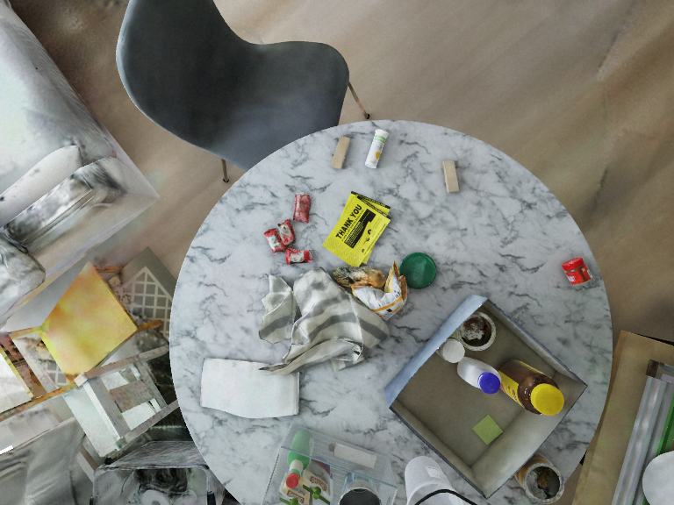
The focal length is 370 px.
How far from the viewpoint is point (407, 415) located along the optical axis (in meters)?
0.838

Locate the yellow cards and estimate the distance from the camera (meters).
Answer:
[347, 238], 0.900 meters

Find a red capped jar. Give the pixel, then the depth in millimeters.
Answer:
(585,275), 828 millimeters

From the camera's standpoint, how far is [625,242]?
159.2 cm

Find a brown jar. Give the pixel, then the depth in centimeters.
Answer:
(519, 374), 77.0 centimeters

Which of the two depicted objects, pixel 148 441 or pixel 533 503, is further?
pixel 148 441

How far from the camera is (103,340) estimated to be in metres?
1.445

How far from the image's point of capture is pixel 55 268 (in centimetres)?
148.1

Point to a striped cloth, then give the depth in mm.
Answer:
(336, 321), 855 mm

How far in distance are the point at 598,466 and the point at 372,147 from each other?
92.0 centimetres

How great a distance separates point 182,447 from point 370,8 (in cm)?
208.6

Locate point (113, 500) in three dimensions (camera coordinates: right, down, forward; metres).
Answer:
(-0.863, 0.958, 1.443)

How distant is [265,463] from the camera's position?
88.7cm

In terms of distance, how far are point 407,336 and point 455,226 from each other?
0.286 metres

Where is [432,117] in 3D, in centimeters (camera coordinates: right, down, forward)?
(42.3, -60.2, 165.8)

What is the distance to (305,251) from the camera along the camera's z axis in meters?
0.900

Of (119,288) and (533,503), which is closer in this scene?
(533,503)

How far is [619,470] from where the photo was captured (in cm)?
87.5

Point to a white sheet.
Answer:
[217, 382]

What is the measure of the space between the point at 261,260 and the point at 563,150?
57.02 inches

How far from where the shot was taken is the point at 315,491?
75.4 cm

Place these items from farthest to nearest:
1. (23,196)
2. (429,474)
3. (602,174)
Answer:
1. (602,174)
2. (23,196)
3. (429,474)
